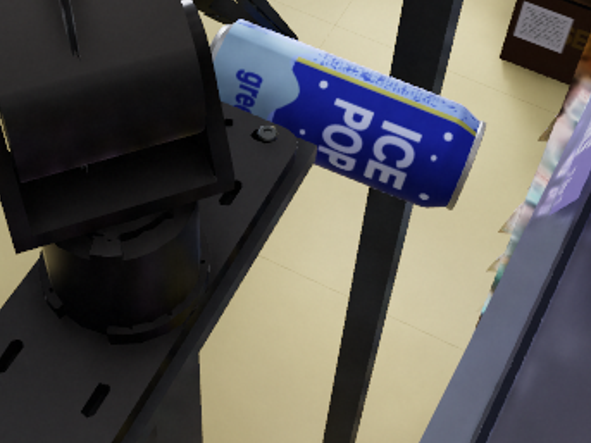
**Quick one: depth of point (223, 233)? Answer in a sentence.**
It's about 0.464 m away.

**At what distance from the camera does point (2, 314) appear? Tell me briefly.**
Depth: 0.437 m.

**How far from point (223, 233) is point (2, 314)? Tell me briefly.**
About 0.097 m apart.

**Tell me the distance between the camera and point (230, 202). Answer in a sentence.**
It's 0.485 m away.

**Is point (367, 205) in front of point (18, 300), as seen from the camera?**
No.

